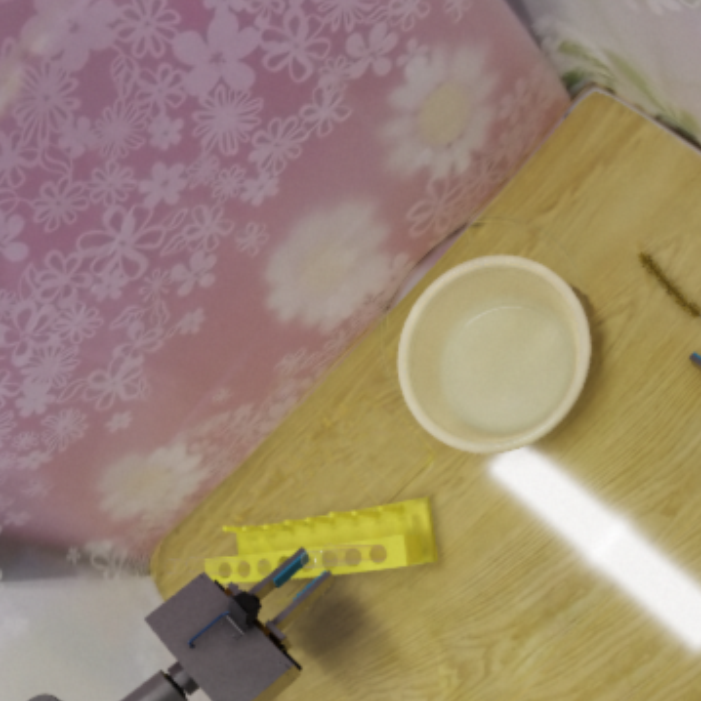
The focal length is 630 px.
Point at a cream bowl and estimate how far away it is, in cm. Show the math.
Pixel: (508, 325)
Endpoints: (449, 444), (539, 263)
Apparent span = √((539 - 449)² + (444 - 263)²) = 202 px
Real span ≈ 22.6 cm
Distance = focal length · real span / apparent span = 630 · 22.6 / 202 = 70.5 cm
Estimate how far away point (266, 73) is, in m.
0.539
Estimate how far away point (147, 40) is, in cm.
46.7
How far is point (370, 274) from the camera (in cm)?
79.9
